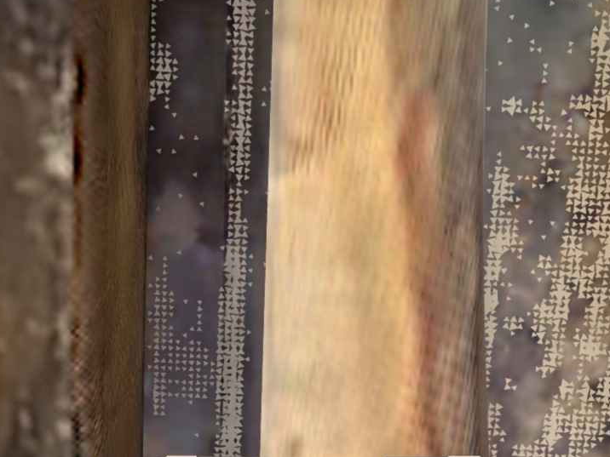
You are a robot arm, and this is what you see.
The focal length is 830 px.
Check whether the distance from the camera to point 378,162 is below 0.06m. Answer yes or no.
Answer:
No.
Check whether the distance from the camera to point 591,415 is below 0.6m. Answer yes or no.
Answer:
Yes.
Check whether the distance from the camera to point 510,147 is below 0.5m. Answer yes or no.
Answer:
Yes.
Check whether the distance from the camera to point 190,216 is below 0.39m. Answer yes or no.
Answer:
Yes.
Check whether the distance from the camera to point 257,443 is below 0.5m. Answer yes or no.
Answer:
Yes.
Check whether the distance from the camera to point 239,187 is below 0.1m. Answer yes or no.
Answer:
No.
